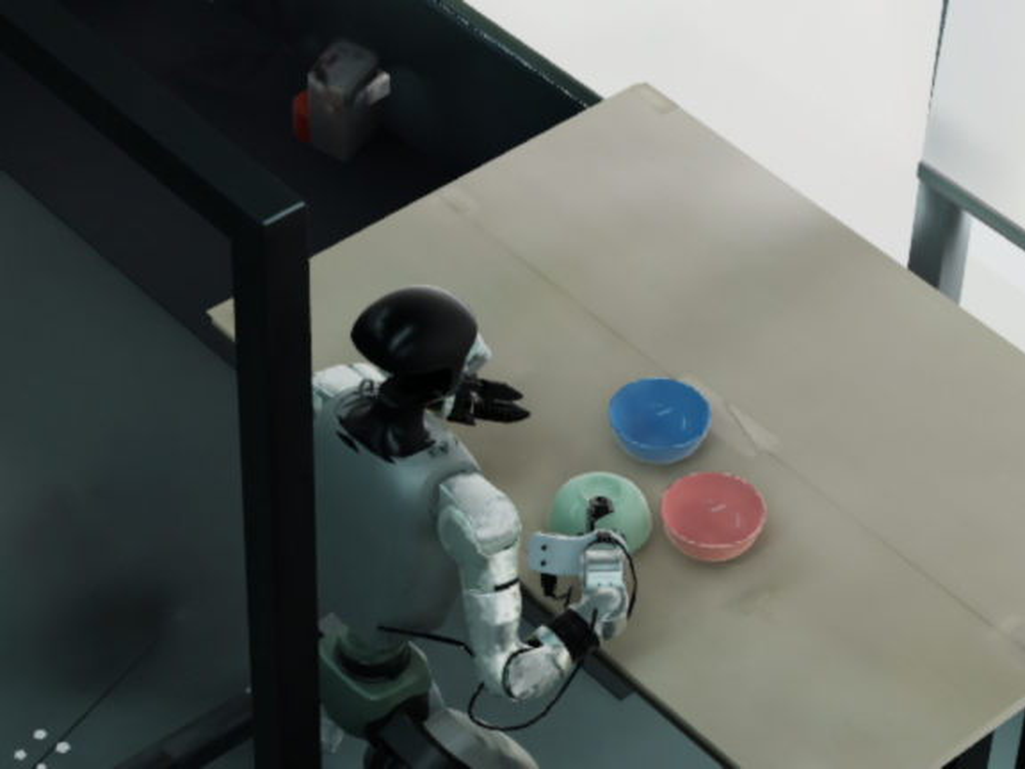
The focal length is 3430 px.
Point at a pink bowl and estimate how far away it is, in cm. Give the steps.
Position in the image: (693, 524)
Opposite edges: (660, 516), (764, 516)
Span in pixels = 764 − 660 = 104 px
Real span ≈ 13.2 cm
Depth = focal length × real span ÷ span in pixels = 3430 × 13.2 ÷ 104 = 435.3 cm
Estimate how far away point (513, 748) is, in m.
4.29
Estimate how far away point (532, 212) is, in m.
4.82
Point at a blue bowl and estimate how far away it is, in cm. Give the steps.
Position in the image: (666, 404)
Opposite edges: (610, 420), (710, 420)
Span in pixels = 710 − 610 = 100 px
Real span ≈ 12.9 cm
Depth = focal length × real span ÷ span in pixels = 3430 × 12.9 ÷ 100 = 442.5 cm
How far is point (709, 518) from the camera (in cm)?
439.1
